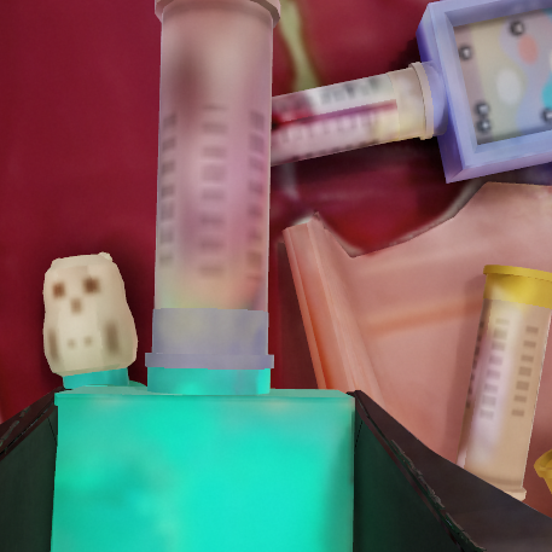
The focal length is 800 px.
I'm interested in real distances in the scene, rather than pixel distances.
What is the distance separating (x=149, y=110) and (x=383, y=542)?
185 mm

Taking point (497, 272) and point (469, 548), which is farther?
point (497, 272)

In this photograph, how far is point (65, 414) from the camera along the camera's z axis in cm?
13.1

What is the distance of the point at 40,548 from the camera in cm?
12.3

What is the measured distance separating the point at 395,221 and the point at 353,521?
0.141 meters

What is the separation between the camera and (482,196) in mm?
257

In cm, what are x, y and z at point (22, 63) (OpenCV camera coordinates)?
(-8.2, -6.9, 26.5)

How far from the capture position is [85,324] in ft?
0.769

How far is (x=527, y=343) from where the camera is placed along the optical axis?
0.766 feet

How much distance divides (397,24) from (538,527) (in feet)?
0.689

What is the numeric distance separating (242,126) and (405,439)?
6.1cm

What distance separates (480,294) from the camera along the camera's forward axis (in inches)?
10.07

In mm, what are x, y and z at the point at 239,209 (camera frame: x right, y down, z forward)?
(-6, -11, 139)

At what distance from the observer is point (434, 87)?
0.777 feet

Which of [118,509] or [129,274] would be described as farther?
[129,274]

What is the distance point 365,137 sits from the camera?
0.242 metres

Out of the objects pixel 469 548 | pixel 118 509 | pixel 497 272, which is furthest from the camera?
pixel 497 272
